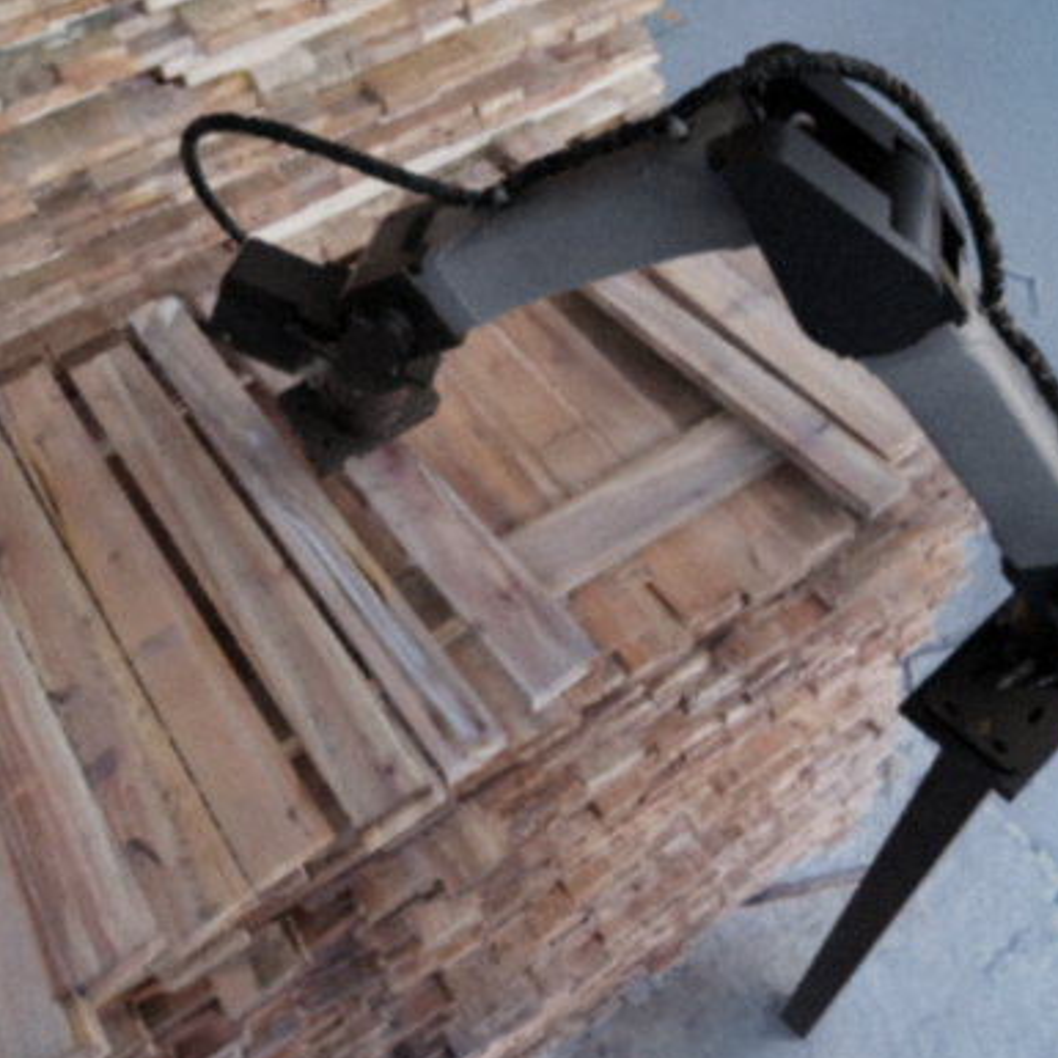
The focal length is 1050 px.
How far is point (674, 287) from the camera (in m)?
0.909
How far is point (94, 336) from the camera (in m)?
0.951
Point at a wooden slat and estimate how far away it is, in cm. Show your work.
Position in the image: (520, 608)
Endpoints: (437, 593), (498, 541)
Size in the image = sqrt((498 - 437)**2 + (593 - 541)**2) = 80 px
True size ~ 5.7 cm
Distance = focal length * true size / size in the image = 1050 * 5.7 / 80 = 74.8 cm
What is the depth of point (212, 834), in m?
0.632
